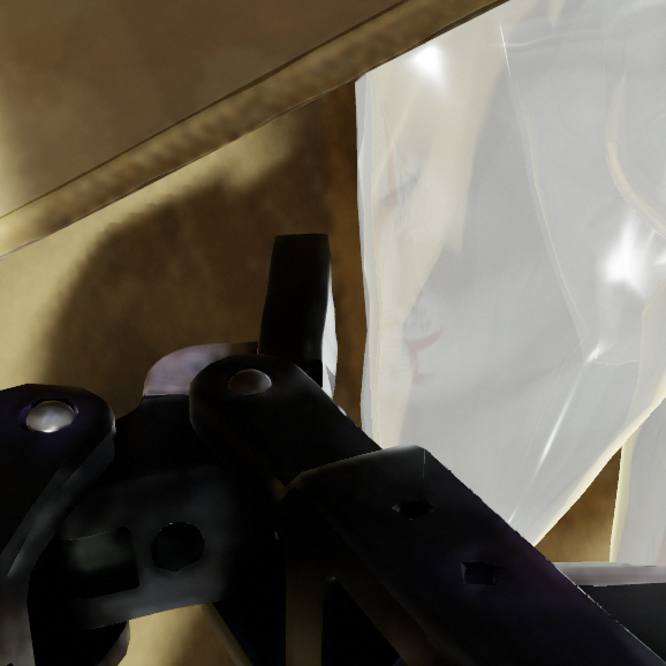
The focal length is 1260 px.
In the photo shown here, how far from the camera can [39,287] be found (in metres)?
0.157

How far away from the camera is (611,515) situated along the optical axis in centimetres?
30.7

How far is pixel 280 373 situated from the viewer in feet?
0.400

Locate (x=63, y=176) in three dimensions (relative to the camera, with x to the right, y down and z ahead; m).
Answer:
(-0.018, -0.010, 0.083)

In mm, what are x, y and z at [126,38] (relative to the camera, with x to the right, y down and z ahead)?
(-13, -18, 76)

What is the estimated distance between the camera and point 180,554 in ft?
0.407

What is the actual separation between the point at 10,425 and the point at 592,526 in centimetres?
20.7

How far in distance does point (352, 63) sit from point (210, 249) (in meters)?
0.124

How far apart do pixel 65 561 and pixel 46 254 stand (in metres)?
0.053

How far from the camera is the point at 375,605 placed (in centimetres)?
9.2

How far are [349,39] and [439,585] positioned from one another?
38 mm

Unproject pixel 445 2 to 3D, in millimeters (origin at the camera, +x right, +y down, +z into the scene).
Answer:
(6, -18, 69)

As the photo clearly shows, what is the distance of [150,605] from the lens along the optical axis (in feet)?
0.403

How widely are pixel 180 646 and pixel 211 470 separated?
0.056 meters

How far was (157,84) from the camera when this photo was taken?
77mm

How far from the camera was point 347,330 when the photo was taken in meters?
0.230

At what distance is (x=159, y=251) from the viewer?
183 mm
